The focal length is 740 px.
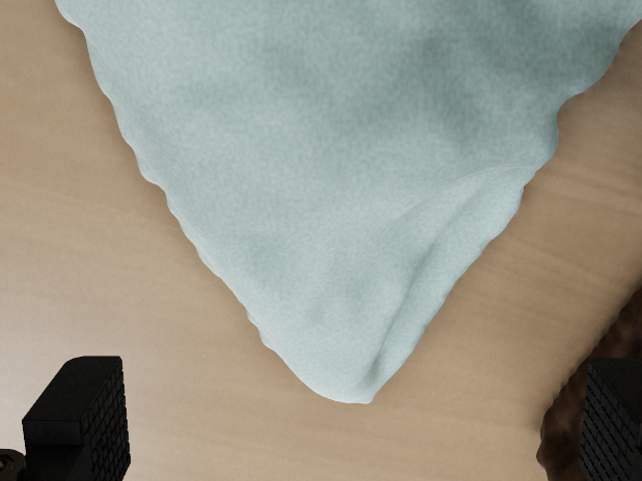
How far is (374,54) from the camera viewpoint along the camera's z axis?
0.123m

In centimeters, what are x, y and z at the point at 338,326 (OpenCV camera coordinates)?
(0.4, 1.8, 15.6)

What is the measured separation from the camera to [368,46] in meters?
0.123

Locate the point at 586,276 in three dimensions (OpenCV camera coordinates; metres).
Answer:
(0.065, 0.009, 0.180)

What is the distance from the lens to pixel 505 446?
0.721 feet

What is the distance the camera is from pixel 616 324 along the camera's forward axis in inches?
7.21

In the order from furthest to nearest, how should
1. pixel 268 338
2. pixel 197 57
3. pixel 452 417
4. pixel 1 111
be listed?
pixel 452 417 → pixel 268 338 → pixel 1 111 → pixel 197 57

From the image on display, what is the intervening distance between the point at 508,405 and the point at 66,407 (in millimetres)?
144

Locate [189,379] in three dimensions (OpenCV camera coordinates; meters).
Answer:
(-0.036, 0.038, 0.204)

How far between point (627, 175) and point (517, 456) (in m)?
0.100

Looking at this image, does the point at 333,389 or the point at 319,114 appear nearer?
the point at 319,114

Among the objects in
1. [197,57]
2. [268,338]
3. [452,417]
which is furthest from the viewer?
[452,417]

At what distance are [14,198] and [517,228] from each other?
115 mm

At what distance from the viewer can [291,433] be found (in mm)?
217

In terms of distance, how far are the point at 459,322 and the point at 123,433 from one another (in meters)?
0.102

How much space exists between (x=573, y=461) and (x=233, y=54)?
137 millimetres

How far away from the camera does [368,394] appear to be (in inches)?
7.63

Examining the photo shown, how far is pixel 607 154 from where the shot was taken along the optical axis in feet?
0.521

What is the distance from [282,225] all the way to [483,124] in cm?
4.0

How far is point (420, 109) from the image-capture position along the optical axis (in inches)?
4.79

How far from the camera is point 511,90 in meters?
0.125

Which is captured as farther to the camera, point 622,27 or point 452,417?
point 452,417
